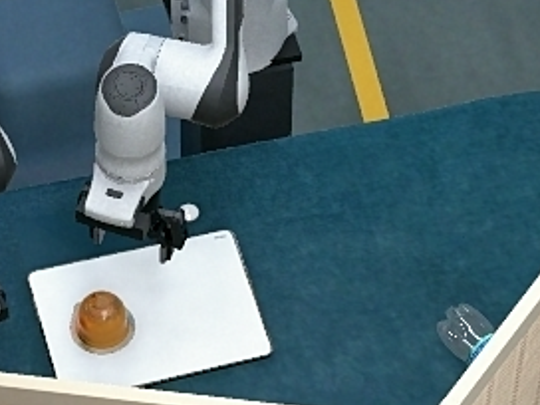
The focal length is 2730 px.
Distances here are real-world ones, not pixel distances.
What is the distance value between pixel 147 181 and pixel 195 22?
564 mm

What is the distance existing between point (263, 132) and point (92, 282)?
1.550 ft

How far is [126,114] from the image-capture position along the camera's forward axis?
3.328 m

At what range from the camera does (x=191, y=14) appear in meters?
3.932

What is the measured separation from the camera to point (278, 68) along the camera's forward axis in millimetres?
3993

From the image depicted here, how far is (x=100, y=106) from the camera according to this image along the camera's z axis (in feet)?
10.967

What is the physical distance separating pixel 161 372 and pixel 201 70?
0.475 metres

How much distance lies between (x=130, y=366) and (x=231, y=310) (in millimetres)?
163

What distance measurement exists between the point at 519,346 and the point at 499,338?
0.084 meters

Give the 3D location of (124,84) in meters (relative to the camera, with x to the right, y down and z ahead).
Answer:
(-0.178, -0.144, 3.339)

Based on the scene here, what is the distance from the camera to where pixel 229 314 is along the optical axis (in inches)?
146.36

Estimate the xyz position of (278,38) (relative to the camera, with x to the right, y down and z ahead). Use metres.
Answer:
(0.013, -0.239, 3.984)

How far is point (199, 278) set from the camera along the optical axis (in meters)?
3.753

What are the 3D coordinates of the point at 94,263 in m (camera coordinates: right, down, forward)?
(-0.242, 0.083, 3.767)

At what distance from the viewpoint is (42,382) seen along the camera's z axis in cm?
253.6

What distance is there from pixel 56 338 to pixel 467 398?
1241 mm

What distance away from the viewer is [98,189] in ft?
11.232

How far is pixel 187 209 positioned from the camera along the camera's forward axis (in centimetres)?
381.8
